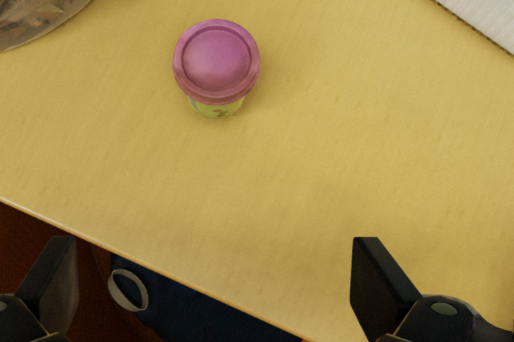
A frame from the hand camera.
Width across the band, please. Approx. 0.033 m.
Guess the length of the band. Approx. 0.049 m.
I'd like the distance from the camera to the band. Approx. 0.566 m.
